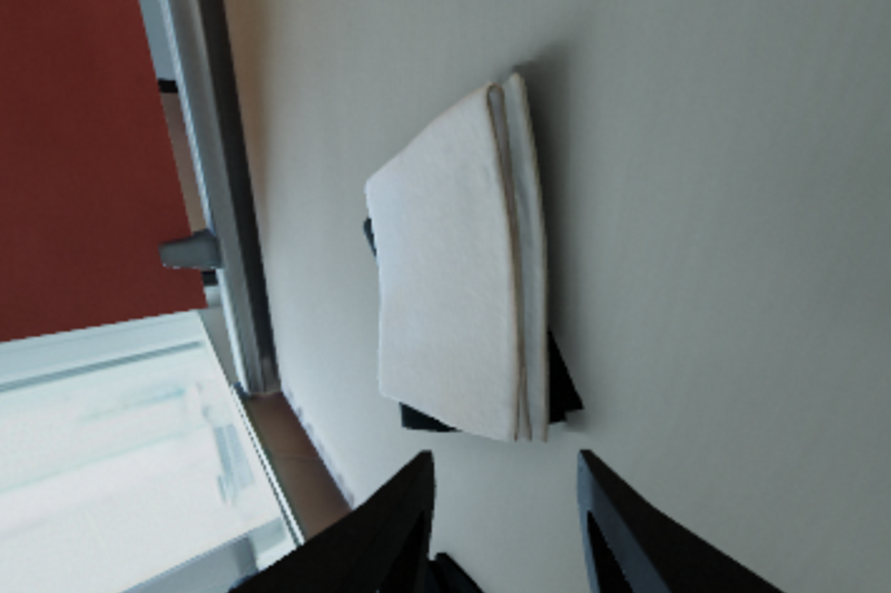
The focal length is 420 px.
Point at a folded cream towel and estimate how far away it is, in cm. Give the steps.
Location: (450, 232)
Edge pixels: (449, 108), (470, 432)
Apparent span = √((470 - 449)² + (432 - 108)²) = 325 px
Real span ≈ 16.3 cm
Distance = focal length × real span / apparent span = 420 × 16.3 / 325 = 21.1 cm
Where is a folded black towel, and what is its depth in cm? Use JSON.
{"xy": [560, 388], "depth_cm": 20.6}
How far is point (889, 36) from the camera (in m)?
0.098
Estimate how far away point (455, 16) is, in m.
0.207
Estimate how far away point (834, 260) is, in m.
0.115
